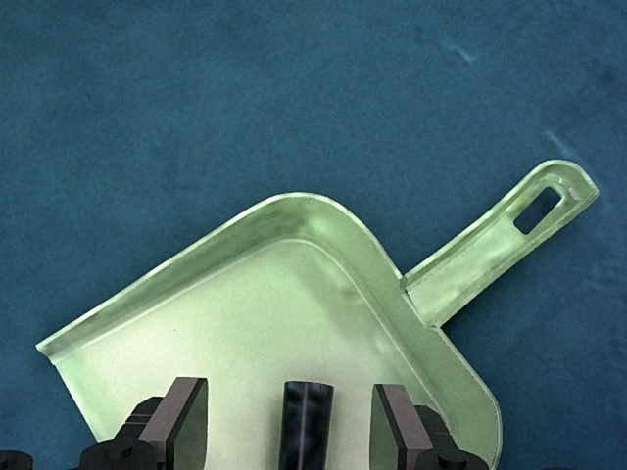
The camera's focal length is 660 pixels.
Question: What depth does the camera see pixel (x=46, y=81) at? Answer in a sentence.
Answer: From the look of it, pixel (x=46, y=81) is 25.9 cm from the camera.

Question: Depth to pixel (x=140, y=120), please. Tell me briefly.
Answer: The depth at pixel (x=140, y=120) is 25.5 cm.

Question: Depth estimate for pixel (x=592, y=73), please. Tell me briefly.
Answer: Pixel (x=592, y=73) lies at roughly 26.6 cm from the camera.

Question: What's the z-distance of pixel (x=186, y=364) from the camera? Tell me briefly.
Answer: Measured from the camera, pixel (x=186, y=364) is 22.2 cm away.

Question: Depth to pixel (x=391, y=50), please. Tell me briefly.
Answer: Pixel (x=391, y=50) sits 26.7 cm from the camera.

